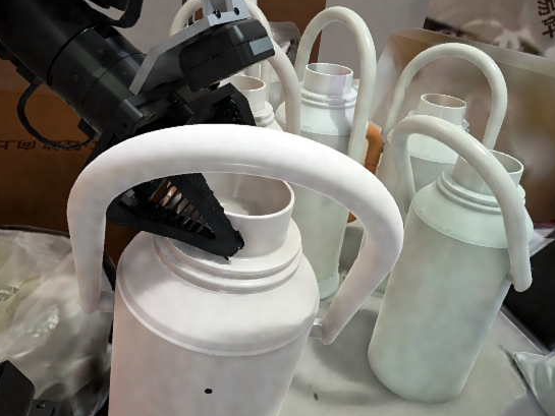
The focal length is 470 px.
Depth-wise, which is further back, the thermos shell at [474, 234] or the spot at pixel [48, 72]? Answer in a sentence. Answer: Measured from the camera, the farther of the thermos shell at [474, 234] and the spot at pixel [48, 72] is the thermos shell at [474, 234].
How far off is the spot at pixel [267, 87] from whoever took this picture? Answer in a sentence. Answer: The spot at pixel [267, 87] is at a depth of 781 millimeters.
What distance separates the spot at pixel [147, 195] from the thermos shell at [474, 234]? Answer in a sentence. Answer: Between the spot at pixel [147, 195] and the thermos shell at [474, 234], the distance is 410 millimeters.
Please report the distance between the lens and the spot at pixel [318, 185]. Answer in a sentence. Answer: The spot at pixel [318, 185] sits 208 millimeters from the camera.
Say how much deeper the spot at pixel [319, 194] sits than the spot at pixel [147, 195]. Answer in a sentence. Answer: Along the depth axis, the spot at pixel [319, 194] lies beyond the spot at pixel [147, 195] by 474 millimeters.
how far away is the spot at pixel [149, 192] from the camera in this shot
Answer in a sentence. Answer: Seen from the camera, the spot at pixel [149, 192] lies at a depth of 267 millimeters.
